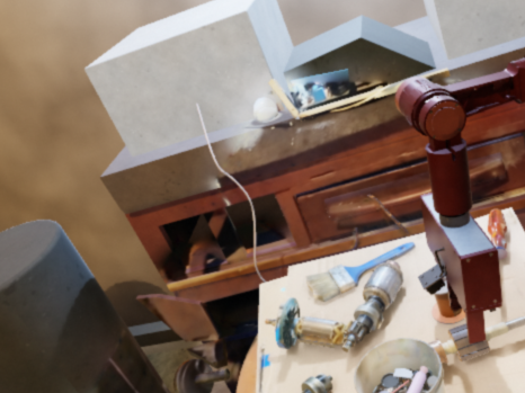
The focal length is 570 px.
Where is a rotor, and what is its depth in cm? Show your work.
Location: (291, 332)
Endpoints: (277, 317), (334, 347)
Apparent size = sqrt((334 - 277)^2 + (347 - 317)^2) = 64 px
Real size ≈ 10.2 cm
Distance = focal length * real size / apparent size = 570 * 10.2 / 64 = 90.8 cm
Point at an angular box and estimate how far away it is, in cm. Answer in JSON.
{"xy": [323, 59], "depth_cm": 107.7}
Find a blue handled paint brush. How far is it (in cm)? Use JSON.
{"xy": [322, 291], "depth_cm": 102.0}
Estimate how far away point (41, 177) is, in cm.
196.8
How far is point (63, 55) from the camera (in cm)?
172.4
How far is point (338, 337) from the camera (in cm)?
88.7
